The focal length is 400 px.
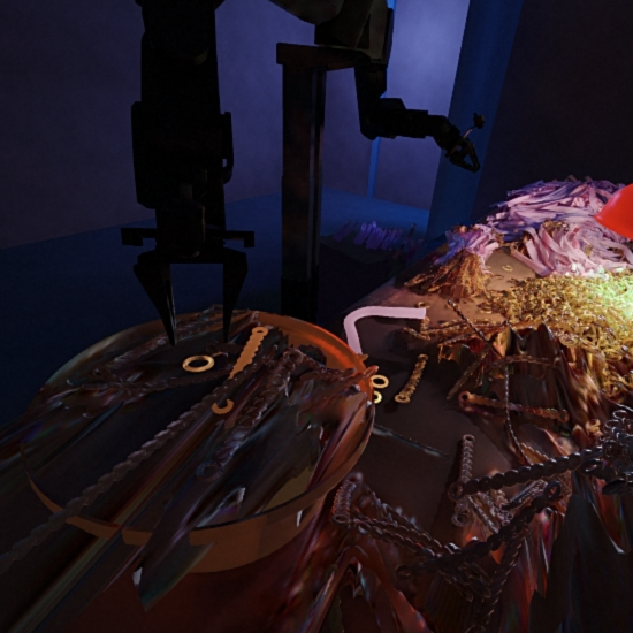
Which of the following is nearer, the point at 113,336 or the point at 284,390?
the point at 284,390

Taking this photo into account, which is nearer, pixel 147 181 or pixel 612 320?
pixel 147 181

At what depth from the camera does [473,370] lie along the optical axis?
611 millimetres

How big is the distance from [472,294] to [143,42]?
74.3 cm

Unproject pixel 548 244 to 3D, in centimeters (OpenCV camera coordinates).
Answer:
(67.8, -20.5, 111.0)

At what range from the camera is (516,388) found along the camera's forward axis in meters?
0.574

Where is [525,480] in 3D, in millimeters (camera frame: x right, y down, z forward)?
(178, 140, 315)

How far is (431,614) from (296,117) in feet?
3.262

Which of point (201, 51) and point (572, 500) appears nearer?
point (572, 500)

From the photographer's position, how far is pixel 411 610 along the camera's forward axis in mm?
316

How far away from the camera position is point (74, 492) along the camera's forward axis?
0.314 metres

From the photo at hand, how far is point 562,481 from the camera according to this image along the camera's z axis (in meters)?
0.329

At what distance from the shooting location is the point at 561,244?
1099mm

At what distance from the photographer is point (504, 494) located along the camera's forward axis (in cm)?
42.7

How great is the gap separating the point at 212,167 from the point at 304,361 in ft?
0.645

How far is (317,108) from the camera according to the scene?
1054 millimetres

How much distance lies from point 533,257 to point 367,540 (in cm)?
101.7
